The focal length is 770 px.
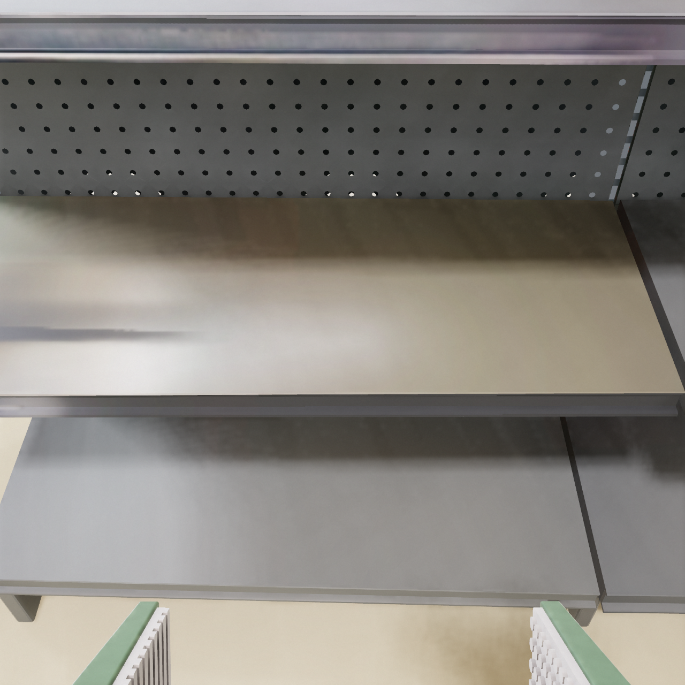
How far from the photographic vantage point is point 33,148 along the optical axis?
776 millimetres

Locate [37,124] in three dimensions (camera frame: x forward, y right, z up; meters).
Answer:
(0.756, -0.301, 0.214)

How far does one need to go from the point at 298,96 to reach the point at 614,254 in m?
0.335

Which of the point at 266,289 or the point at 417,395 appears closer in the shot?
the point at 417,395

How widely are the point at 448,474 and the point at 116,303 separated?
0.457 metres

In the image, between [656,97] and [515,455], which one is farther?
[515,455]

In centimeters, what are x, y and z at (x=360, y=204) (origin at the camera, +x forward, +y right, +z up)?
(79.0, 1.8, 14.2)

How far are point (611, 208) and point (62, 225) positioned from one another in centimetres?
55.5

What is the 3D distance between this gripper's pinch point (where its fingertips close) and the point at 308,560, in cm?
68.3

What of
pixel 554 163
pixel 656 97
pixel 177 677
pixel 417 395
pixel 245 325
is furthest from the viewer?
pixel 177 677

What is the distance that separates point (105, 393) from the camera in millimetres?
620

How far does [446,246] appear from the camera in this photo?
2.431 ft

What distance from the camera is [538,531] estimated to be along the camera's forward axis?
2.898 feet

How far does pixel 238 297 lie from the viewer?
0.696m

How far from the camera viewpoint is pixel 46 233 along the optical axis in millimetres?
764

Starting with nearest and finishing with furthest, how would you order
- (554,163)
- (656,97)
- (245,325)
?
(245,325), (656,97), (554,163)

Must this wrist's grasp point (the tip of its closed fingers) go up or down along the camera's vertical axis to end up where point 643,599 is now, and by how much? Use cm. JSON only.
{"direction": "down", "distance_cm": 20.8}

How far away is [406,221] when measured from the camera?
0.769m

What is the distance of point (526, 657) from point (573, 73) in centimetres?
65.7

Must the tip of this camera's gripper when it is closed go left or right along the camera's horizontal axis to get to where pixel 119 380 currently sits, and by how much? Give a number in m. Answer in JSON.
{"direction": "left", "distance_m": 0.184}

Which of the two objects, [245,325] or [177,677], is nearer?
[245,325]

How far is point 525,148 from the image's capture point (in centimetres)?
76.1

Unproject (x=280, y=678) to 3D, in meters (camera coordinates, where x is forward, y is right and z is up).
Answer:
(0.903, -0.073, -0.395)

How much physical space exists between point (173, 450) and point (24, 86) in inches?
17.92

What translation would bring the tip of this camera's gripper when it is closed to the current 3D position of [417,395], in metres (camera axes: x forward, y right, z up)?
(0.423, 0.059, 0.030)

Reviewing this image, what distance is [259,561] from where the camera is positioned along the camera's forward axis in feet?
2.819

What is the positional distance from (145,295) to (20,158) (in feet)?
0.739
